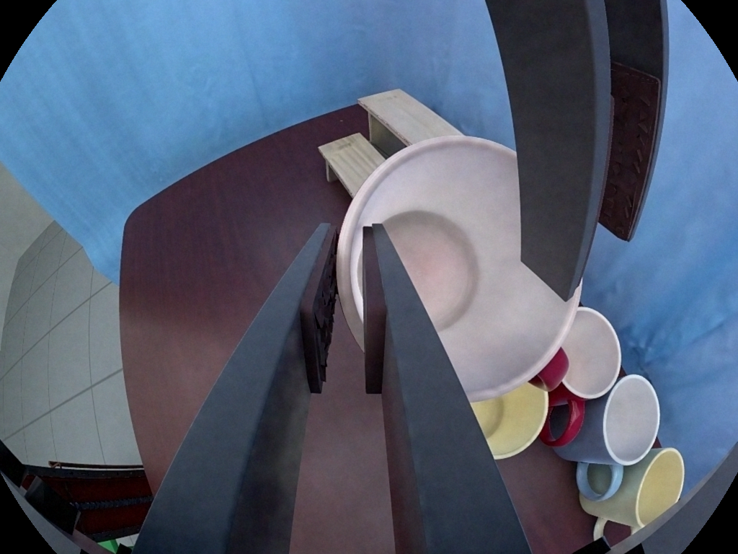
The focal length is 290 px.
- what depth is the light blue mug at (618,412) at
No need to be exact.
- Maybe 20 cm.
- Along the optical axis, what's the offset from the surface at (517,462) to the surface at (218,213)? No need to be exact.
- It's 18 cm deeper.
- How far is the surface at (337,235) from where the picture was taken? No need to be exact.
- Its depth is about 9 cm.
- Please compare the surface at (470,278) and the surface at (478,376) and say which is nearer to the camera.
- Pretty sure it's the surface at (478,376).
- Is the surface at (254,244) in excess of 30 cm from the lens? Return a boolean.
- true
